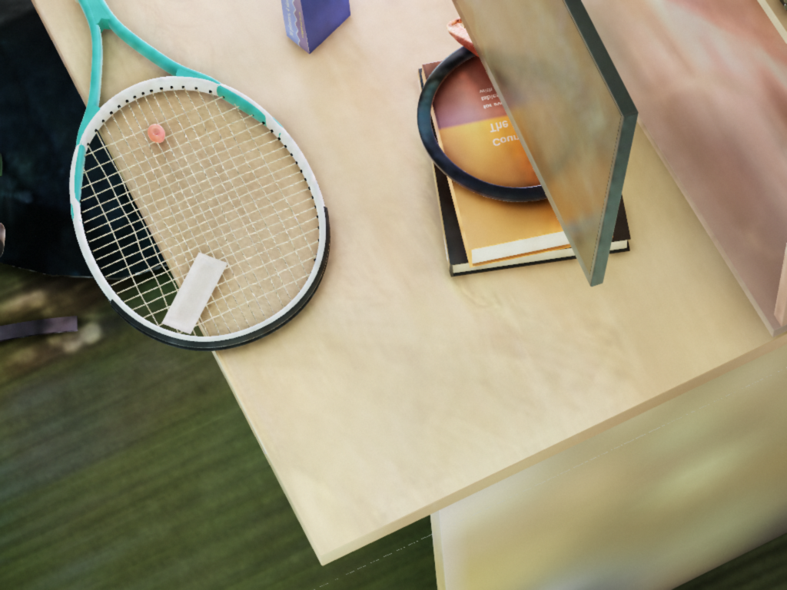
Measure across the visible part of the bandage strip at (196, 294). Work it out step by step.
Physical span: about 3.5 cm
Edge pixels: (181, 286), (208, 300)
Span in pixels = sqrt((208 - 181)^2 + (300 - 286)^2) = 30 px
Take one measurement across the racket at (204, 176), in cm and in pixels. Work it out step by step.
Physical span: about 28.0 cm
Edge pixels: (70, 173), (316, 180)
Span in pixels = sqrt((316 - 70)^2 + (180 - 173)^2) = 246 px
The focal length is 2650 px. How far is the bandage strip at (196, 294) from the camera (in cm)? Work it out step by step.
Depth = focal length * physical span / span in pixels = 2650 * 3.5 / 30 = 309.2 cm
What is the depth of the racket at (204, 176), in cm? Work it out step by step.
Depth = focal length * physical span / span in pixels = 2650 * 28.0 / 246 = 301.6 cm
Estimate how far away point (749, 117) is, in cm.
300.5
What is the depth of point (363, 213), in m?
2.993
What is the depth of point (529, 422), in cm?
286.8
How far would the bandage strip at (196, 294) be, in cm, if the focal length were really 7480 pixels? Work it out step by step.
Depth = focal length * physical span / span in pixels = 7480 * 3.5 / 30 = 872.7 cm
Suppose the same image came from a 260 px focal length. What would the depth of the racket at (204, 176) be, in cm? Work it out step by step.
Depth = focal length * physical span / span in pixels = 260 * 28.0 / 246 = 29.6 cm
